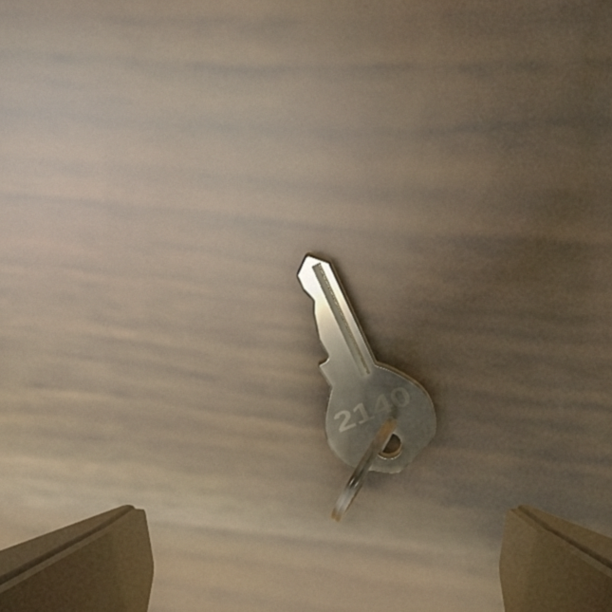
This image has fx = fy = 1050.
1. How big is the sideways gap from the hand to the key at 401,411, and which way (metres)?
Right 0.012 m.
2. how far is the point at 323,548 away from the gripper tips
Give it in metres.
0.058 m.
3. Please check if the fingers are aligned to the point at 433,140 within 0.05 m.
Yes.
